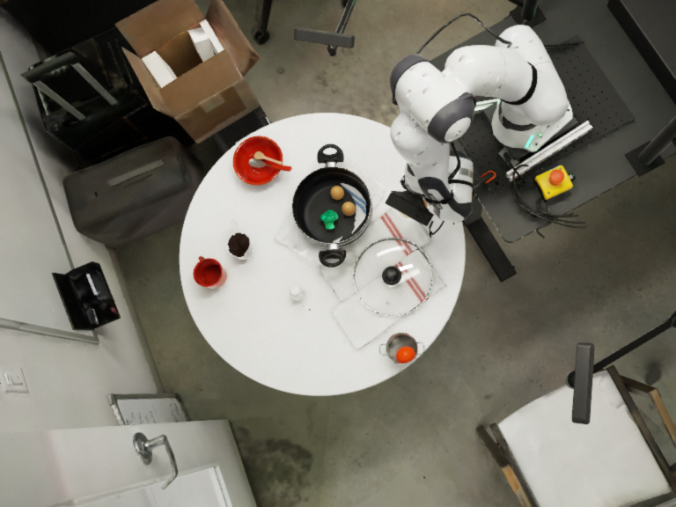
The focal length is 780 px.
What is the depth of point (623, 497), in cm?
253.9
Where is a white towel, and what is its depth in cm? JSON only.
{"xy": [362, 330], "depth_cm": 235.7}
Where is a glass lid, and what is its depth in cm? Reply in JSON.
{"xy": [387, 280], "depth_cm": 232.7}
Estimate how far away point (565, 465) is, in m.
2.555
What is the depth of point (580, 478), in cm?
255.2
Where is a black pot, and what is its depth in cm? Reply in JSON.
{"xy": [316, 188], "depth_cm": 246.2}
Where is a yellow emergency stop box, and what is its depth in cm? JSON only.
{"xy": [552, 192], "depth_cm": 212.6}
